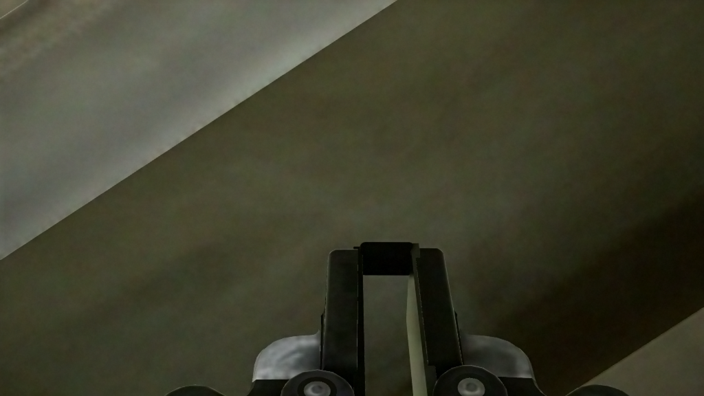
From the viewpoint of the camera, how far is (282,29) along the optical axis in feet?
0.23

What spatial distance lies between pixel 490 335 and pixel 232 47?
26.3cm

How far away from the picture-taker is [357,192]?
208mm

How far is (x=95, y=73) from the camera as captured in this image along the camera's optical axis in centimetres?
6.6

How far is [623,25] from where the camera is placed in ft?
0.68

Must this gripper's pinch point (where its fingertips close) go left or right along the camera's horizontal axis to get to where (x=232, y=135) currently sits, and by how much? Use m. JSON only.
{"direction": "left", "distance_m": 0.035}

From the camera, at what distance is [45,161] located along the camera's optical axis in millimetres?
70

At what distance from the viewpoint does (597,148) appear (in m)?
0.25

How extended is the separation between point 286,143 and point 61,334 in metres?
0.08

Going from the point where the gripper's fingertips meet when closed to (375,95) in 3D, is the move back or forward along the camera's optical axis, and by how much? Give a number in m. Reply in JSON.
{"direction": "forward", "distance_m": 0.022}

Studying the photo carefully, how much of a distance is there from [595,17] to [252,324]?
13.4 centimetres

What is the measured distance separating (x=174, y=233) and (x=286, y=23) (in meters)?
0.12

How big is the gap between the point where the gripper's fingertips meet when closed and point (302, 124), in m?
0.04

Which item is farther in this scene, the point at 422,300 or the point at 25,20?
the point at 422,300

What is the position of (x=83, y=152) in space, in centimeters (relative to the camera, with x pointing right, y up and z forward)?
(-2.6, 0.4, 7.1)

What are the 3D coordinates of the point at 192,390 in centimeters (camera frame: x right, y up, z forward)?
(-2.5, -3.0, 11.6)

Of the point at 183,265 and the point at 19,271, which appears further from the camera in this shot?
the point at 183,265

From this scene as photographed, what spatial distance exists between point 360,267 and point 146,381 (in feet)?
0.35

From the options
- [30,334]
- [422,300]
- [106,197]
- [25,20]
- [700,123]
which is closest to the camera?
[25,20]

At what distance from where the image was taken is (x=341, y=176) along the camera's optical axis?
20.0cm

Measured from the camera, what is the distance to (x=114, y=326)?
202mm

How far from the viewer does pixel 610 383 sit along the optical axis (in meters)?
0.24

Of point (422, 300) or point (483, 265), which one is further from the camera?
point (483, 265)

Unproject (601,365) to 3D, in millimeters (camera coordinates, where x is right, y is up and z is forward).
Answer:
(136, -91, 405)

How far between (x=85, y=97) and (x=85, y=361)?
0.16m

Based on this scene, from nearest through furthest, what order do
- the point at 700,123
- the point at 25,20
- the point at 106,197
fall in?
the point at 25,20 → the point at 106,197 → the point at 700,123

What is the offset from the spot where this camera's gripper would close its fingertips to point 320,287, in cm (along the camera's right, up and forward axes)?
(-1.7, -0.9, 7.1)
